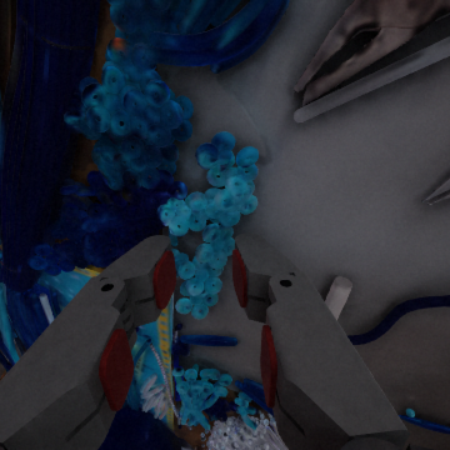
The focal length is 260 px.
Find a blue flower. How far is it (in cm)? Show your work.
Pixel: (219, 141)
Opposite edges: (209, 168), (220, 132)
Span in the image = sqrt((220 - 209)^2 + (168 - 132)^2) = 38 px
Actual span: about 2.2 cm
Distance = focal length * actual span / span in the image = 260 * 2.2 / 38 = 15.1 cm
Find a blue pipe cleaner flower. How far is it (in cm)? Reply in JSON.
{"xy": [148, 111], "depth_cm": 14.8}
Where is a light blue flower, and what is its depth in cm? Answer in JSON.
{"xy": [218, 240], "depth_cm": 18.8}
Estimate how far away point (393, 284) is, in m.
0.174
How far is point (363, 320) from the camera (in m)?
0.196
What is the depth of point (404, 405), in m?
0.225
